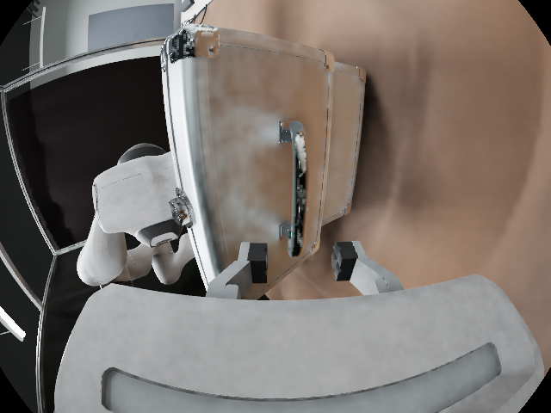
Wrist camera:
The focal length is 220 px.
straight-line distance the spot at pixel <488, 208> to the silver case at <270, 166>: 26.7 cm
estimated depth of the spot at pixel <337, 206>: 35.0 cm
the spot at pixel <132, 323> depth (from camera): 6.1 cm
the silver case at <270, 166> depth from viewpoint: 16.8 cm
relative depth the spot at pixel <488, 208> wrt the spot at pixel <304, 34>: -15.0 cm
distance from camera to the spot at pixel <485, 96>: 14.4 cm
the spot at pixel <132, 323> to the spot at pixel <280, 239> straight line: 16.2 cm
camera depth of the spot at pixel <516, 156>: 13.3 cm
